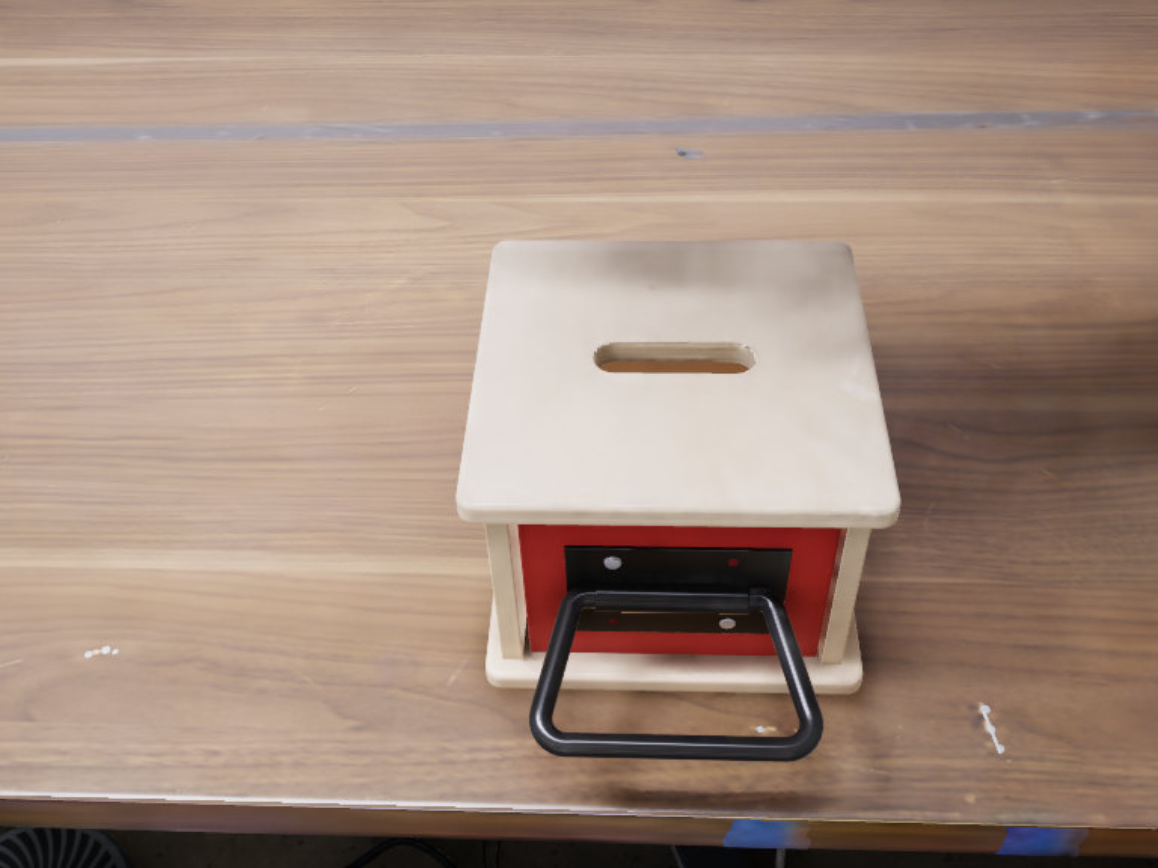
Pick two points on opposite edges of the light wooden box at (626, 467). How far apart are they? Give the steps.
Actual size: about 14.8 cm
Edge pixels: (460, 467), (894, 467)
Apparent size = 894 - 460 = 434 px
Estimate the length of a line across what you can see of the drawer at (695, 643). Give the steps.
Actual size: about 11.3 cm
Edge pixels: (529, 641), (818, 645)
Apparent size = sqrt((818 - 529)^2 + (645 - 641)^2) = 289 px
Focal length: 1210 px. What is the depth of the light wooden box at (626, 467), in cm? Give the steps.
Distance = focal length * actual size / apparent size = 1210 * 14.8 / 434 = 41.3 cm
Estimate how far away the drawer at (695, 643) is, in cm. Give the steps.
Distance = focal length * actual size / apparent size = 1210 * 11.3 / 289 = 47.3 cm
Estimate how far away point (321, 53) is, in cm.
85.7
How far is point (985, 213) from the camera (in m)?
0.700
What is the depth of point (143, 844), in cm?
136.6
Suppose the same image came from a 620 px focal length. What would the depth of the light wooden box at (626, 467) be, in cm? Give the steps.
Distance = focal length * actual size / apparent size = 620 * 14.8 / 434 = 21.1 cm
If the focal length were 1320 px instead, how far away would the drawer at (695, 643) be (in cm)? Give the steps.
Distance = focal length * actual size / apparent size = 1320 * 11.3 / 289 = 51.6 cm
